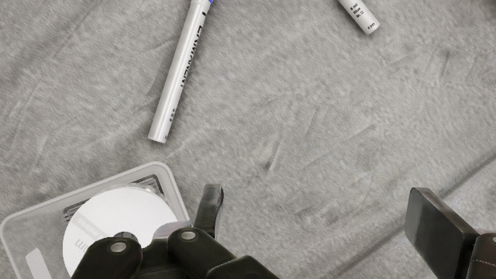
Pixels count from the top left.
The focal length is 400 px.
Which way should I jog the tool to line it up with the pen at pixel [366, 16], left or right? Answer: The side of the gripper that the pen at pixel [366, 16] is on is the right.
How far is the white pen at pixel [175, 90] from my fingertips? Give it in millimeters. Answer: From the fingertips, the distance to the white pen at pixel [175, 90] comes to 172 mm.
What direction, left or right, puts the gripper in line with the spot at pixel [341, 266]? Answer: To reach the spot at pixel [341, 266], the hand has to go right.
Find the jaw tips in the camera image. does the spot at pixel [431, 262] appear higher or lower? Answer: In the camera image, the spot at pixel [431, 262] appears lower than the jaw tips.
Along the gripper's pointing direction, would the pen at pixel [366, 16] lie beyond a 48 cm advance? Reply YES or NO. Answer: NO.
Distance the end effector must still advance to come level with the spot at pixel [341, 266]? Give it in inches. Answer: Counting only the direction the gripper points, the spot at pixel [341, 266] is ahead of the jaw tips by 5.7 in.
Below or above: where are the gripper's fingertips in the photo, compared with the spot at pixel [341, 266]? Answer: The gripper's fingertips appear above the spot at pixel [341, 266] in the photo.
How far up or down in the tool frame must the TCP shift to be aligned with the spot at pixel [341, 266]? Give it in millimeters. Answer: The gripper's vertical error to the spot at pixel [341, 266], expressed in its own frame, is 137 mm down.
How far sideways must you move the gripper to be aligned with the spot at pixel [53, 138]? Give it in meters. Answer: Lining my fingers up with the spot at pixel [53, 138] takes a sideways move of 0.174 m left.
